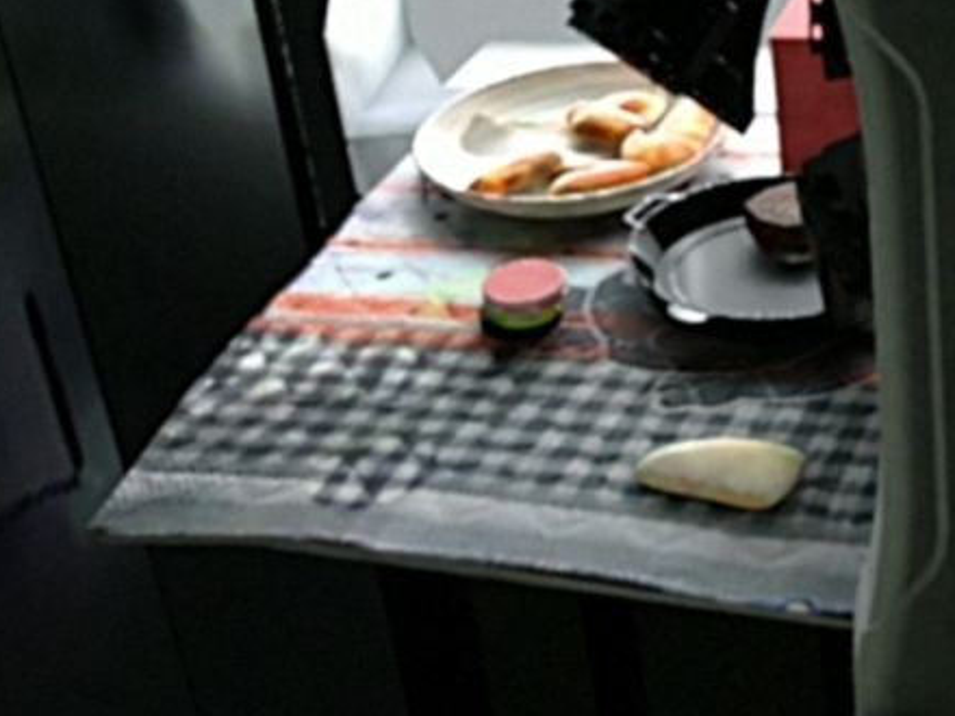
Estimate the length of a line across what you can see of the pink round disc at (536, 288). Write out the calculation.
True span ≈ 4.5 cm
Edge pixels: (481, 288), (568, 288)
Apparent span = 568 − 481 = 87 px
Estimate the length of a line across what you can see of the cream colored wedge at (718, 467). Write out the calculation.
True span ≈ 6.8 cm
Edge pixels: (647, 456), (796, 481)
Apparent span = √((796 − 647)² + (481 − 456)²) = 151 px
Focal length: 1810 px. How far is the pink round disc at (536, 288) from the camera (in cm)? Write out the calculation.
Distance = focal length × true span / apparent span = 1810 × 4.5 / 87 = 93.6 cm
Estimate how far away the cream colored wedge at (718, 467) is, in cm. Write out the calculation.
Distance = focal length × true span / apparent span = 1810 × 6.8 / 151 = 81.5 cm
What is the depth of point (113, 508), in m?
0.835
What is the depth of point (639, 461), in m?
0.817
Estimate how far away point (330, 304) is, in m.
0.980
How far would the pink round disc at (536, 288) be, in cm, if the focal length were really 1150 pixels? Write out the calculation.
Distance = focal length × true span / apparent span = 1150 × 4.5 / 87 = 59.5 cm
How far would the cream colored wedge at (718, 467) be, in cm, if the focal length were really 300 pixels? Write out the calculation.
Distance = focal length × true span / apparent span = 300 × 6.8 / 151 = 13.5 cm
